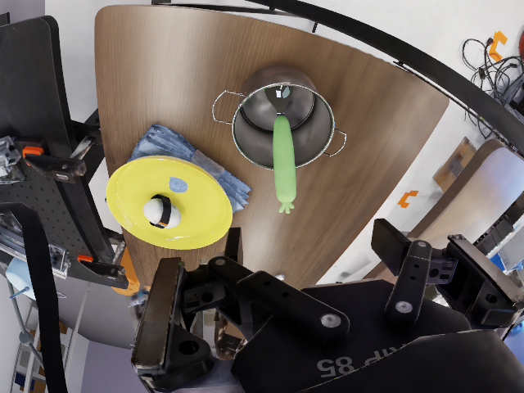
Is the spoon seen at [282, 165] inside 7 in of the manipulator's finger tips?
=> yes
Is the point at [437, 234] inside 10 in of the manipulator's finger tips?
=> yes
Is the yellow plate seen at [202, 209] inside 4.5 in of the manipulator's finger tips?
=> no
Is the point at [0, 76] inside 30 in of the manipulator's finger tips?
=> yes
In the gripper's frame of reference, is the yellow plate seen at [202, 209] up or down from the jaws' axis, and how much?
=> down: 2.3 in
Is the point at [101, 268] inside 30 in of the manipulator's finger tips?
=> yes
